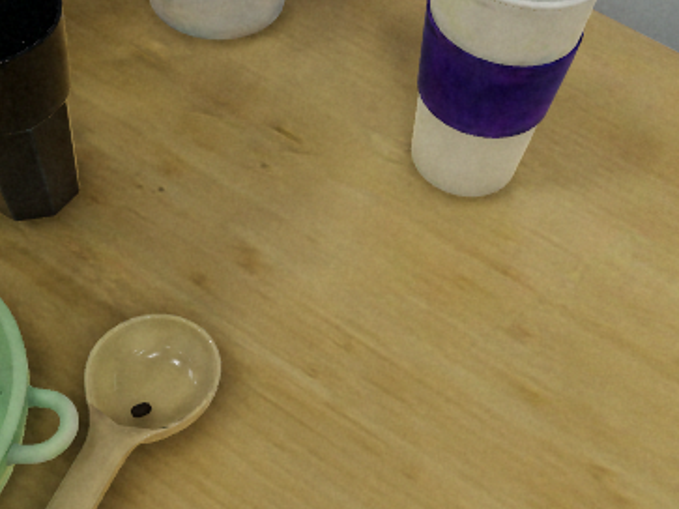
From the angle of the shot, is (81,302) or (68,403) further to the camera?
(81,302)

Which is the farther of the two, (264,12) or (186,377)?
(264,12)

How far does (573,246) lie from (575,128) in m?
0.10

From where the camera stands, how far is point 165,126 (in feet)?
1.84

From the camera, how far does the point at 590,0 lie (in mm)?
415

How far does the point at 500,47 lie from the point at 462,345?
0.16 metres

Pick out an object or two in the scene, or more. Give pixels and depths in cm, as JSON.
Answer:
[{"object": "wooden spoon", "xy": [174, 380], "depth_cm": 46.3}, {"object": "white cup", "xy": [474, 145], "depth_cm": 50.0}, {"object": "black cup", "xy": [6, 94], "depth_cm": 41.9}]

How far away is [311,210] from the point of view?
20.96 inches

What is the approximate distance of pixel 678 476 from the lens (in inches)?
17.84

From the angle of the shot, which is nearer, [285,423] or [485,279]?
[285,423]

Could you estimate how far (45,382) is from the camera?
1.510ft

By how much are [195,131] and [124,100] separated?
0.05 metres

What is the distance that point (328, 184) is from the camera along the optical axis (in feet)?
1.79

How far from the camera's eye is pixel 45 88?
434 mm

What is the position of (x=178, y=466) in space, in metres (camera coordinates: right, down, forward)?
(-0.077, 0.103, 0.440)

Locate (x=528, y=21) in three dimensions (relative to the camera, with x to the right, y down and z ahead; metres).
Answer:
(0.090, -0.111, 0.416)

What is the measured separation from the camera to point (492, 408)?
1.535 ft

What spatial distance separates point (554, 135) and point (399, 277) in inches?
6.28
